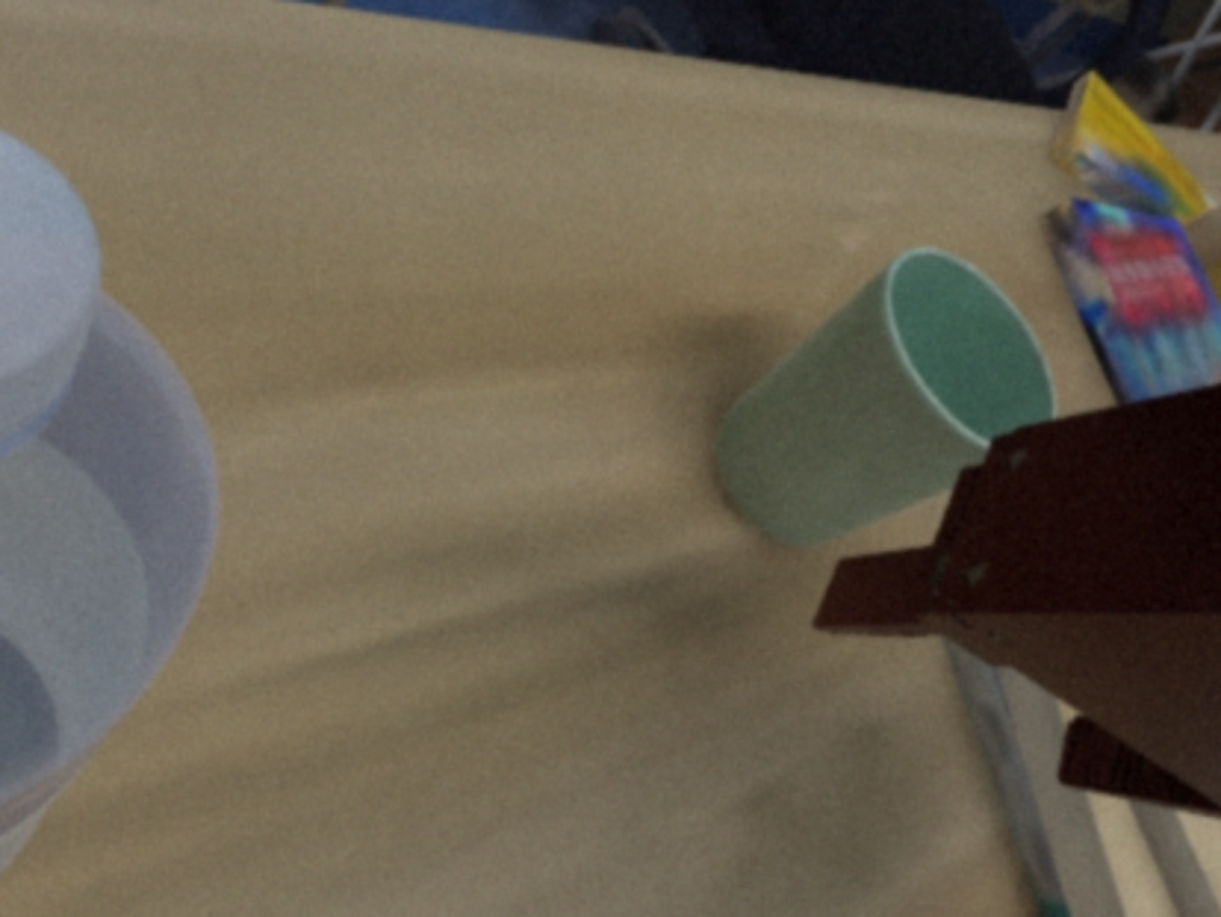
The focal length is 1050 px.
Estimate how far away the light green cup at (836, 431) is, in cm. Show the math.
Actual size: about 12.2 cm
Endpoints: (734, 502), (1015, 309)
Size in the image = sqrt((1015 - 734)^2 + (502 - 309)^2) = 341 px
Distance = focal length * actual size / size in the image = 1050 * 12.2 / 341 = 37.6 cm
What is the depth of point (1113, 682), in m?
0.198
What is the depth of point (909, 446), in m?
0.332
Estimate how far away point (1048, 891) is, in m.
0.384
